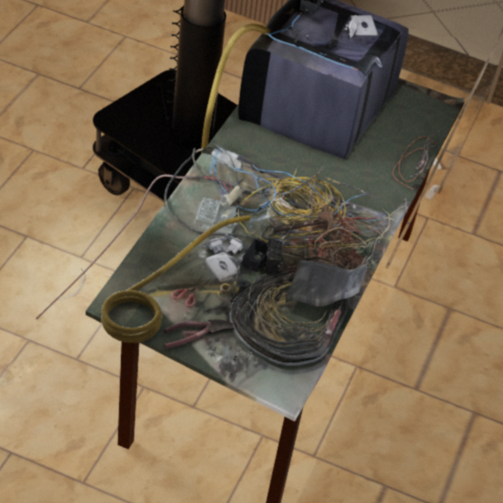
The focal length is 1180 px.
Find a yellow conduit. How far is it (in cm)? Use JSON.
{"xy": [148, 328], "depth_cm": 362.1}
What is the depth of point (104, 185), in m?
5.06
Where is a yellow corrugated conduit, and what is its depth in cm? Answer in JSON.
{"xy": [210, 113], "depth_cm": 431.4}
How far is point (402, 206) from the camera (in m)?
4.13
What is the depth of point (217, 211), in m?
4.07
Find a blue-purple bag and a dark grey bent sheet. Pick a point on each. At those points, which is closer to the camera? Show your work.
Blue-purple bag: at (278, 103), depth ≈ 426.9 cm
Dark grey bent sheet: at (312, 286), depth ≈ 381.2 cm
Compare the depths: 381.2 < 426.9
Answer: dark grey bent sheet
